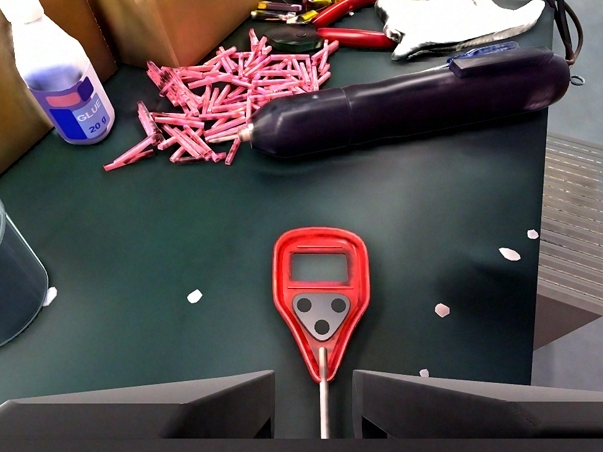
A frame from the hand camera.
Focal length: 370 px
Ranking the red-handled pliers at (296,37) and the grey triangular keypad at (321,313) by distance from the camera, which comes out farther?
The red-handled pliers.
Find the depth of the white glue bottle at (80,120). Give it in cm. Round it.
20 centimetres.
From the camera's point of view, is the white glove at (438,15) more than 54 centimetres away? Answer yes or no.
No
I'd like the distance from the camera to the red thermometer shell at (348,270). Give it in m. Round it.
About 0.17 metres.
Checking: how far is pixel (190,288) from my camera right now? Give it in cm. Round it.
I'd estimate 17 centimetres.
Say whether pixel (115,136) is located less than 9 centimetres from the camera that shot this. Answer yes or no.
No
